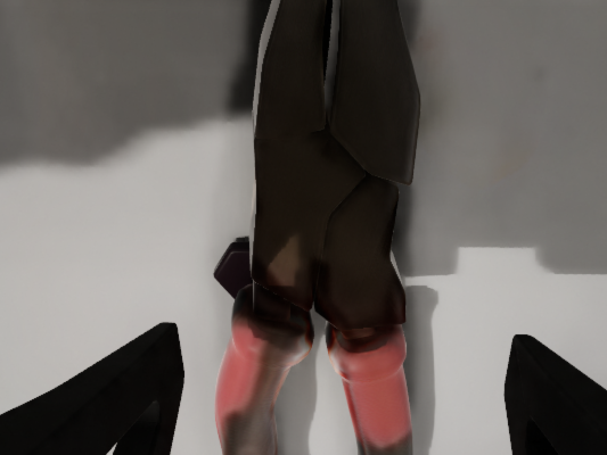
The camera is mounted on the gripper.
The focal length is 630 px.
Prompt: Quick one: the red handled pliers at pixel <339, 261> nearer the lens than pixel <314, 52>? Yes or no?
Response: no

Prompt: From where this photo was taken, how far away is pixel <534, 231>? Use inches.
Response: 5.4 inches

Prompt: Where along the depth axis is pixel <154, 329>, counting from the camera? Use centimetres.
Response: 11.0 centimetres

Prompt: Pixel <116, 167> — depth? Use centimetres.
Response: 13.5 centimetres

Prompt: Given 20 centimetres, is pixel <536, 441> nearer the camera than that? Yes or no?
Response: yes

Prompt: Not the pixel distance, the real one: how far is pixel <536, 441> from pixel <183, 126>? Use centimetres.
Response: 8.7 centimetres

